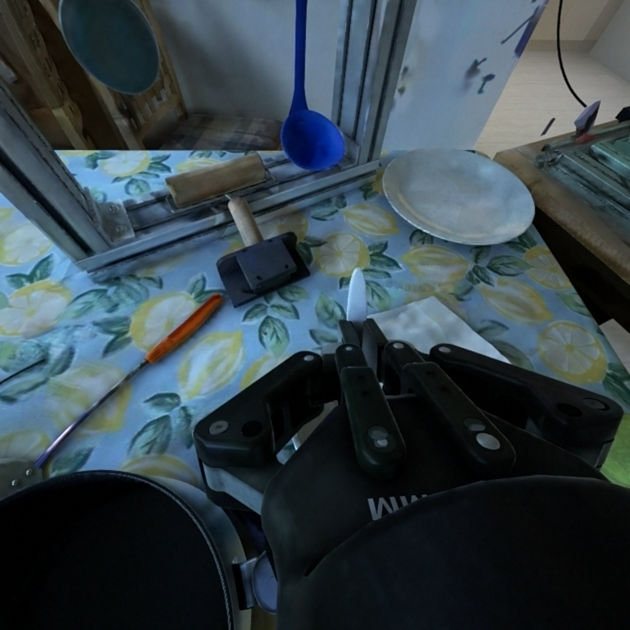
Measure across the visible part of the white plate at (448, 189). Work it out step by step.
True size ≈ 21.9 cm
Edge pixels: (384, 171), (532, 220)
Size in pixels = sqrt((532 - 384)^2 + (220 - 171)^2) = 156 px
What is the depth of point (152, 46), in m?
0.232
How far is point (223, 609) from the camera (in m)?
0.206
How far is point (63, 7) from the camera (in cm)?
20.5
